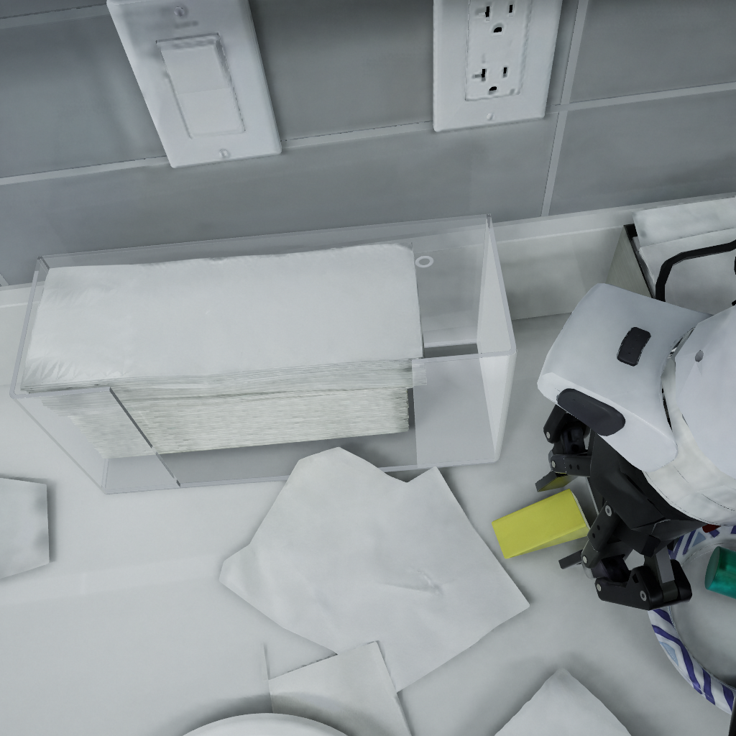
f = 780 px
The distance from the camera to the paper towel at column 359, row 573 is 55.1 centimeters.
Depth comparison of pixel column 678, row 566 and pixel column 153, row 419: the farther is pixel column 153, row 419.
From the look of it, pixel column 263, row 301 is 48.6 centimeters from the camera.
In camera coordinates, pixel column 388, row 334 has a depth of 47.5 centimeters.
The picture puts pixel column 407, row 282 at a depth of 48.2 centimeters.
